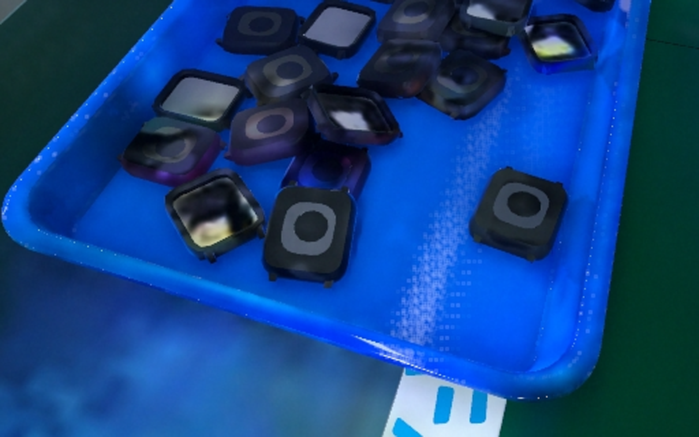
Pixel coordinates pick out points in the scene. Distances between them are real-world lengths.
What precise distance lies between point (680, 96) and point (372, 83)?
166mm

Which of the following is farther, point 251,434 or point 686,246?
point 686,246

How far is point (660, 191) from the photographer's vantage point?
0.313 meters

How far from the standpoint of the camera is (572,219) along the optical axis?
0.286m

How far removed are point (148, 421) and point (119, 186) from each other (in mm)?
119

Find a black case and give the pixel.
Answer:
[415,67]

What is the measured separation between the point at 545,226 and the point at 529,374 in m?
0.082

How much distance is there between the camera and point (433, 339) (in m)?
0.261

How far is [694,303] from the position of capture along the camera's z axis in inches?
10.85

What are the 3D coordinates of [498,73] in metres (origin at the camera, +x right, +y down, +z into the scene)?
(0.078, -0.076, 0.345)

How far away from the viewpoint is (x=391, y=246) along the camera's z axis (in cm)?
28.9

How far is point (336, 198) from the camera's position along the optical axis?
0.938 feet

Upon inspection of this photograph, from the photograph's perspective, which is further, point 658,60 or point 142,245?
point 658,60

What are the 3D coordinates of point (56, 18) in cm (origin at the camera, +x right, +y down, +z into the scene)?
(-18.0, -12.3, 40.7)

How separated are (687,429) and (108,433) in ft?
0.702

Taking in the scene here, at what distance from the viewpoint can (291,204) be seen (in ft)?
0.940

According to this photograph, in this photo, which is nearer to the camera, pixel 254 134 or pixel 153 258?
pixel 153 258

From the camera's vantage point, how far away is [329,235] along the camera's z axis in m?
0.278
